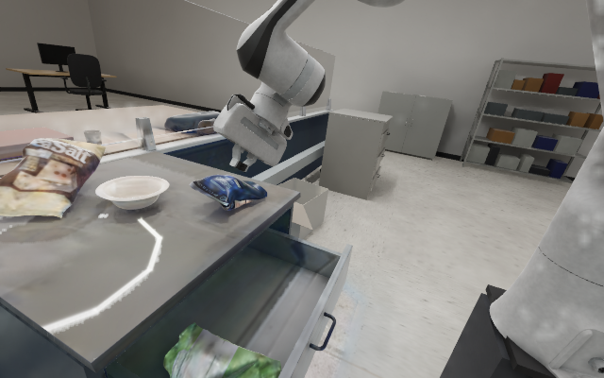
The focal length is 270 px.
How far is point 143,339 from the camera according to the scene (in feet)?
1.91

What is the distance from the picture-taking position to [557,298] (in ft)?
1.18

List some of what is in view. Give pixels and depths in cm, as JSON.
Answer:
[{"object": "blue chip bag", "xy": [240, 195], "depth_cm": 69.1}, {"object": "white bowl", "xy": [141, 193], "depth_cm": 70.4}]

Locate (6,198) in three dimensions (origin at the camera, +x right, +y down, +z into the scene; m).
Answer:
(-0.600, 0.020, 0.540)

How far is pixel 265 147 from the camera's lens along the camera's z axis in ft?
2.06

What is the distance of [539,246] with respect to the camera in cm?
39.4

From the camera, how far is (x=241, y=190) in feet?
2.29

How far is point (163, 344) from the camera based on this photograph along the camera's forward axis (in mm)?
576

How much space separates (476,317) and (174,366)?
0.57 m

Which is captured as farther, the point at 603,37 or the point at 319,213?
the point at 319,213

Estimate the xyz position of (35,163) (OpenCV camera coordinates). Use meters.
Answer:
(-0.584, -0.057, 0.583)

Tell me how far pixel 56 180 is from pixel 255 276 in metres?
0.54

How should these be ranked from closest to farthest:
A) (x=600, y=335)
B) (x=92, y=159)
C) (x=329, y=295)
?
(x=600, y=335) < (x=329, y=295) < (x=92, y=159)

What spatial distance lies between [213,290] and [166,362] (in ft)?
0.77

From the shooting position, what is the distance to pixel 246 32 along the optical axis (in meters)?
0.46

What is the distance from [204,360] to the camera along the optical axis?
48.1 centimetres

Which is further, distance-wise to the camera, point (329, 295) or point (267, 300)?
point (267, 300)

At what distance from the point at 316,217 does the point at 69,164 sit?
1.82 meters
